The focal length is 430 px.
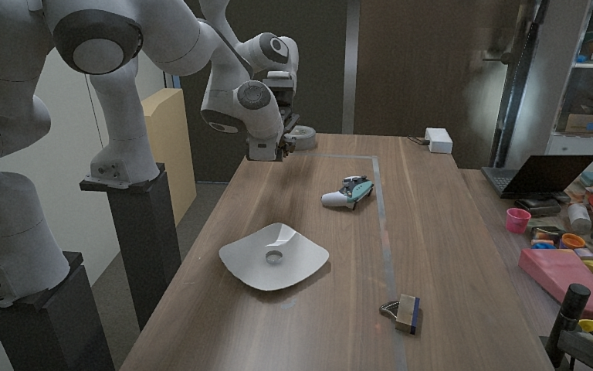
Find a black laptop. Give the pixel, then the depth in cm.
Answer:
(546,177), 143.4 cm

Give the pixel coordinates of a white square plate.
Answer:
(279, 237)

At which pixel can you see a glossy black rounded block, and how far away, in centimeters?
(540, 204), 140.9 centimeters

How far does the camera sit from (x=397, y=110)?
9.286 ft

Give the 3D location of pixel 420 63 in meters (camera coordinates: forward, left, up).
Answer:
(2.676, -0.772, 0.757)

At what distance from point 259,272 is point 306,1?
2069 millimetres

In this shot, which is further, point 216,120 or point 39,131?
point 216,120

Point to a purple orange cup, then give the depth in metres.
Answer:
(575, 239), 1.222 metres

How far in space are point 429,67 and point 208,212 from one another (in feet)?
5.573

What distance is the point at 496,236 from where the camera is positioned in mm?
1306

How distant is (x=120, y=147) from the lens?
4.164 ft

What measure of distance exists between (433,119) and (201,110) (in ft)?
7.149

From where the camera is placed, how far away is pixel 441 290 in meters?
0.908

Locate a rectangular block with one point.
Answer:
[405,306]

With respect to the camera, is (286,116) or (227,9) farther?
(227,9)

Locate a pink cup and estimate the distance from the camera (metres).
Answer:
[517, 224], 1.301 metres

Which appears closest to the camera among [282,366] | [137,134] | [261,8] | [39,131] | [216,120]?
[282,366]

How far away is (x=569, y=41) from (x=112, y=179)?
2280mm

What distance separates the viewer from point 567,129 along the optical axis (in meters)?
2.346

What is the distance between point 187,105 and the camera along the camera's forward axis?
9.708 ft

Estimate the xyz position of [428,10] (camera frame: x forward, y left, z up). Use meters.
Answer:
(2.533, -0.776, 1.031)

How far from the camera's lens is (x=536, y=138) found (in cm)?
250.8

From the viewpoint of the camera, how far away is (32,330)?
0.910 meters
